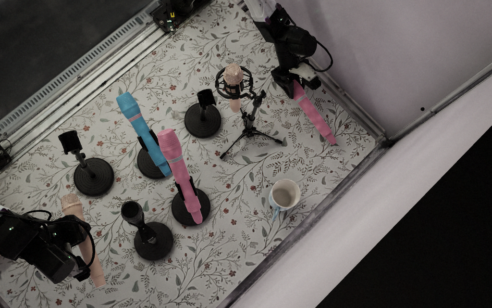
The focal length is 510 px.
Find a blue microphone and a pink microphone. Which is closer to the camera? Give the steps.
Blue microphone: pixel (133, 117), depth ≈ 128.1 cm
Pink microphone: pixel (166, 140), depth ≈ 111.6 cm
Comparison: 111.6 < 128.1
Closer to the camera: pink microphone
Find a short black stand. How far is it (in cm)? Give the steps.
Location: (201, 126)
Edges: (184, 121), (217, 109)
Apparent span = √((217 - 184)² + (121 - 109)²) = 35 px
True span ≈ 10.8 cm
Distance = focal length × true span / apparent span = 510 × 10.8 / 35 = 157.4 cm
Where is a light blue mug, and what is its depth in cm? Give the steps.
Location: (285, 193)
Edges: (272, 186), (289, 208)
Apparent span = √((289 - 272)² + (208 - 186)²) = 28 px
True span ≈ 7.7 cm
Distance = focal length × true span / apparent span = 510 × 7.7 / 28 = 140.2 cm
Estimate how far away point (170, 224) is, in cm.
148.7
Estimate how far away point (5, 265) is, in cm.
141.8
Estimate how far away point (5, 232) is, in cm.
97.5
